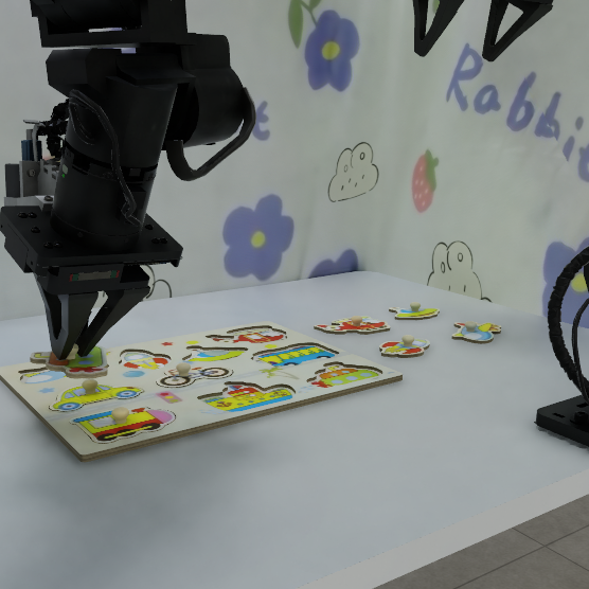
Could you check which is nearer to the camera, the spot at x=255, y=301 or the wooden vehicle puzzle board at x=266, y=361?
the wooden vehicle puzzle board at x=266, y=361
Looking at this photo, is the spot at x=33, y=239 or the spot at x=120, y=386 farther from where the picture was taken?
the spot at x=120, y=386
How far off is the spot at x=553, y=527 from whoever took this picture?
approx. 180.9 centimetres
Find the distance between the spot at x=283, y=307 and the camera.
approx. 92.6 centimetres
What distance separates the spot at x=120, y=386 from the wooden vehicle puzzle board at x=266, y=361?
approx. 14.6 centimetres
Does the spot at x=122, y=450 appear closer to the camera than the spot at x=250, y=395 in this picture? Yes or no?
yes
